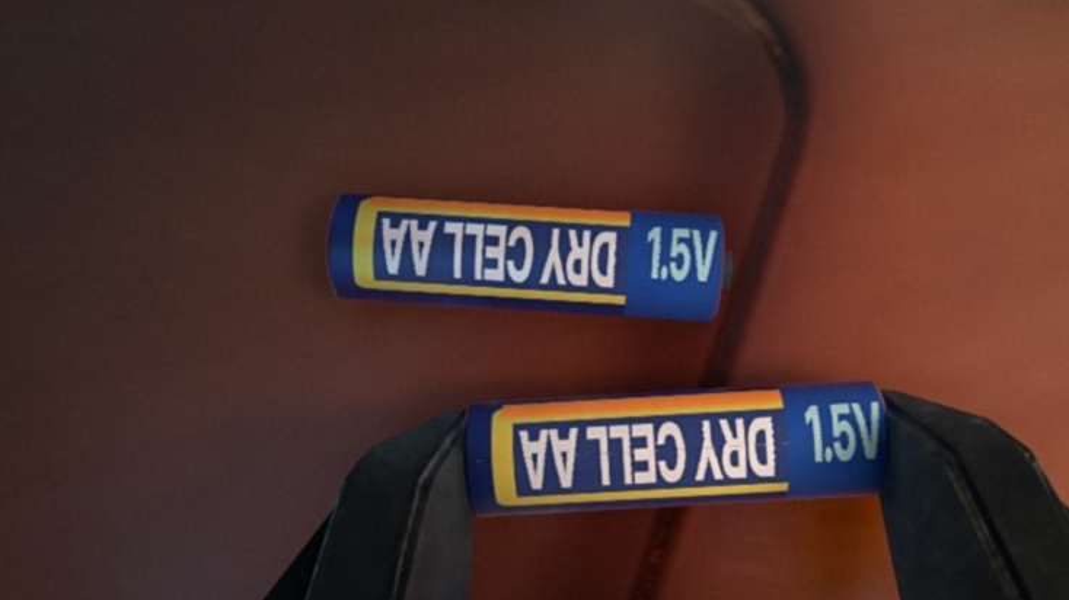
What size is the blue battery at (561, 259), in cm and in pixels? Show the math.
Actual span ≈ 5.0 cm
Edge pixels: (326, 244), (732, 270)
Span in pixels = √((732 - 326)² + (270 - 244)²) = 407 px
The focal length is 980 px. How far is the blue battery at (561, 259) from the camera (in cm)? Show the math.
Distance = focal length × actual span / span in pixels = 980 × 5.0 / 407 = 12.0 cm
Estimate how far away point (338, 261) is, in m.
0.12
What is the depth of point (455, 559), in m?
0.10
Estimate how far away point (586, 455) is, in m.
0.11
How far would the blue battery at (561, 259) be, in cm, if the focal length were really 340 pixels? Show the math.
Distance = focal length × actual span / span in pixels = 340 × 5.0 / 407 = 4.2 cm
